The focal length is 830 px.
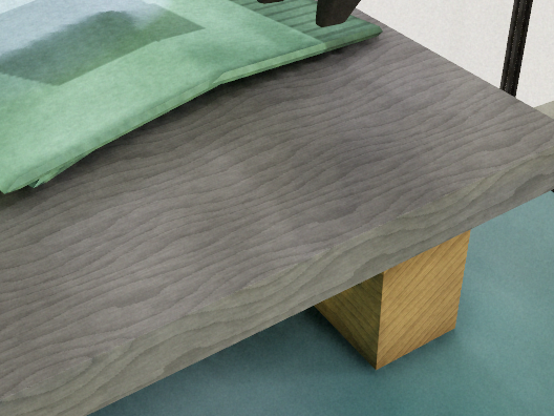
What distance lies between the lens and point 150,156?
273 millimetres

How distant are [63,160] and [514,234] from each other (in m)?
0.224

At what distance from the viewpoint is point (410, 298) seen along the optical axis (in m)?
0.315

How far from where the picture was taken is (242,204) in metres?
0.253

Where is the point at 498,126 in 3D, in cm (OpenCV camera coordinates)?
(7.2, -2.7, 28.3)

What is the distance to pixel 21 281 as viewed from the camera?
0.228 metres

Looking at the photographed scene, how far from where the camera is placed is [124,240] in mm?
241

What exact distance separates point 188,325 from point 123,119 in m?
0.075

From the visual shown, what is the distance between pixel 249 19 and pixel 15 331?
0.164 meters

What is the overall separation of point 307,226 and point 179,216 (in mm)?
38

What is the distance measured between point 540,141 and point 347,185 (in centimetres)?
6.6

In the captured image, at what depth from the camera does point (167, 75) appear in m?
0.281

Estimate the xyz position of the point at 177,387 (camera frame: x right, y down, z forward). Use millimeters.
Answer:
(-38, 69, 323)

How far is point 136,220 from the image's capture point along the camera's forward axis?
0.248 meters

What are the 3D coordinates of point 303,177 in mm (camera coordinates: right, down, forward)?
(8, -10, 263)

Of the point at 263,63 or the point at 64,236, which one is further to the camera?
the point at 263,63

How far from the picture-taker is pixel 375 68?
12.34 inches

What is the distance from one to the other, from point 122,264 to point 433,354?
0.152 m

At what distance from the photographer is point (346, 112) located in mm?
291
